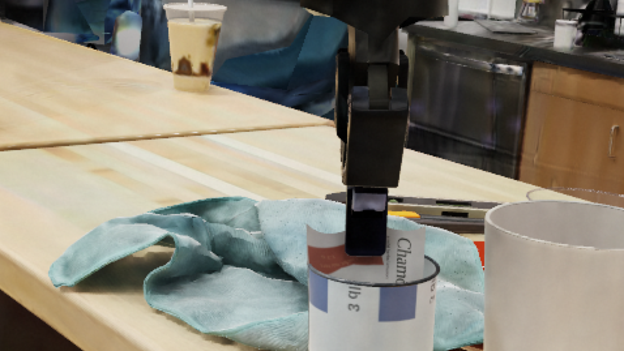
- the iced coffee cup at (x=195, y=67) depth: 177 centimeters
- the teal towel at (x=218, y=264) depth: 90 centimeters
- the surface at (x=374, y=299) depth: 59 centimeters
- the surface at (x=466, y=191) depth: 123 centimeters
